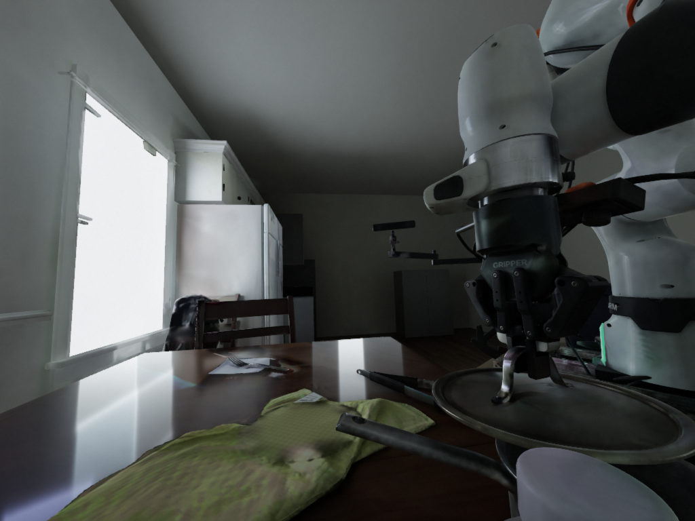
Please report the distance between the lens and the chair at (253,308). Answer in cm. About 118.4 cm from the camera.
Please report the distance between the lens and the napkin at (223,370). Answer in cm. About 72.7 cm from the camera.
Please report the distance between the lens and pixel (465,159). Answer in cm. About 27.6 cm from the camera.
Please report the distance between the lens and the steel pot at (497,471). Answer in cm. About 21.8 cm from the camera.
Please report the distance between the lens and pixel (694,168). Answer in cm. About 35.8 cm from the camera.
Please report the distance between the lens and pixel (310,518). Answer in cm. About 25.9 cm from the camera.
